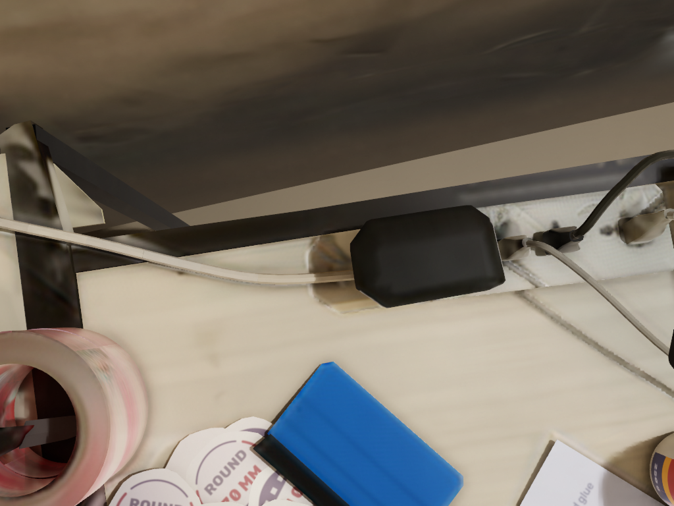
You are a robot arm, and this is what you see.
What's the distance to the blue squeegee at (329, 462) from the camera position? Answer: The estimated depth of the blue squeegee at (329, 462) from the camera is 0.557 meters.
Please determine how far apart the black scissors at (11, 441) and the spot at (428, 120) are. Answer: The straight-line distance between the black scissors at (11, 441) and the spot at (428, 120) is 0.705 meters.
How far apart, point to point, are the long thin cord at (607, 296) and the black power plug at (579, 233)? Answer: The distance from the long thin cord at (607, 296) to the black power plug at (579, 233) is 0.045 meters.
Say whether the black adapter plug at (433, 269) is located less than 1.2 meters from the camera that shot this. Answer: yes
